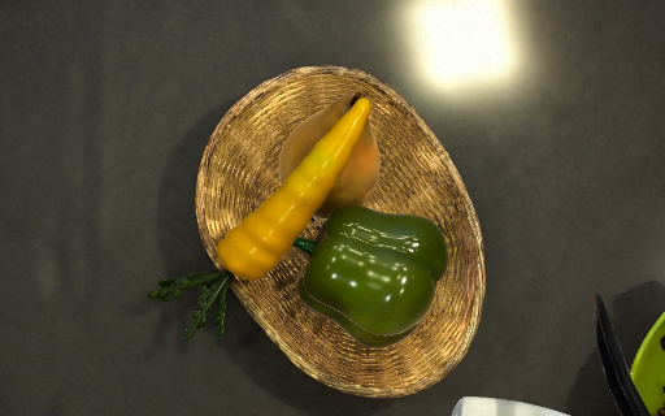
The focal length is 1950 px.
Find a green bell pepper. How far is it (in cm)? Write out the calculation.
Position in the image: (369, 284)
Edges: (318, 230), (431, 305)
Size in the image = sqrt((431 - 318)^2 + (305 - 230)^2) = 136 px
Actual size ≈ 9.2 cm
Distance = focal length * actual size / size in the image = 1950 * 9.2 / 136 = 131.9 cm
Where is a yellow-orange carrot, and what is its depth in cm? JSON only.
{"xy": [288, 204], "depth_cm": 121.4}
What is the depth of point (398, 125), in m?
1.286
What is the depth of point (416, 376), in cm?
125.1
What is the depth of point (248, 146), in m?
1.290
